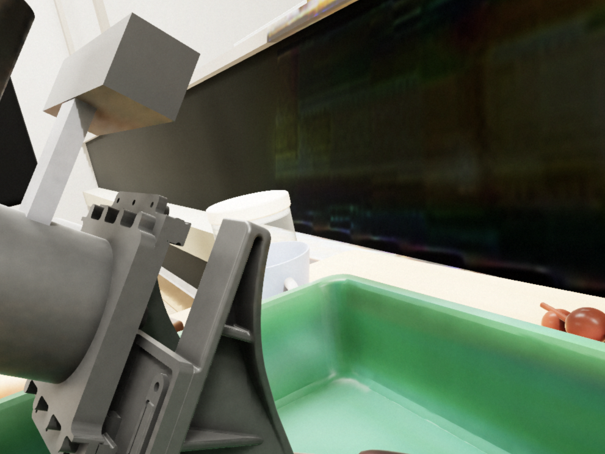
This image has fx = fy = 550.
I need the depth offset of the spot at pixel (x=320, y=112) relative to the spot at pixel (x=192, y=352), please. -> 807 mm.
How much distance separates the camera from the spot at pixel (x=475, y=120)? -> 676 mm.
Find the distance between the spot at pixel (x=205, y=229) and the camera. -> 1474 mm.
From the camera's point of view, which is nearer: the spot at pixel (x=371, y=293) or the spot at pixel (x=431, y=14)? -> The spot at pixel (x=371, y=293).
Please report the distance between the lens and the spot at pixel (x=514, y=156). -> 640 mm.
